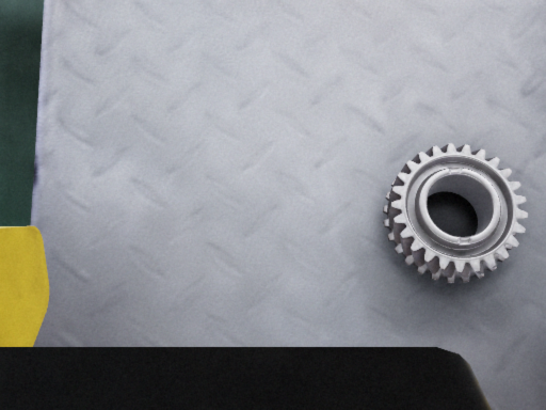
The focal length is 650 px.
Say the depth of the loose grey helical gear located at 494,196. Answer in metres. 0.319 meters
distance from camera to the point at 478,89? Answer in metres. 0.372 meters
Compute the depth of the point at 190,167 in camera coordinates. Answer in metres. 0.357 meters
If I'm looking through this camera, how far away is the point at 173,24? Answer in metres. 0.386 meters
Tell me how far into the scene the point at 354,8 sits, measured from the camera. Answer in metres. 0.390 meters
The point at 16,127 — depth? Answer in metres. 1.132 meters
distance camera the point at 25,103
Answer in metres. 1.147 meters
